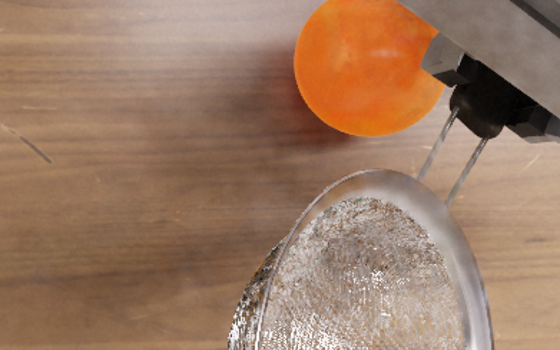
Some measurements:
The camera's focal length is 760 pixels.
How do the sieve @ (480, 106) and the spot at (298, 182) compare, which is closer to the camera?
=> The sieve @ (480, 106)
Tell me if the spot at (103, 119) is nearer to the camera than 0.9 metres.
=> Yes
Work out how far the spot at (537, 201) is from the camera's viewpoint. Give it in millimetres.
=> Approximately 463 millimetres
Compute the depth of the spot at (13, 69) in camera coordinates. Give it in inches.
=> Approximately 16.3 inches
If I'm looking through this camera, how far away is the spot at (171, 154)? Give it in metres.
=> Approximately 0.429 metres
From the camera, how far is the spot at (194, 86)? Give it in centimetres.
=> Approximately 42.9 centimetres
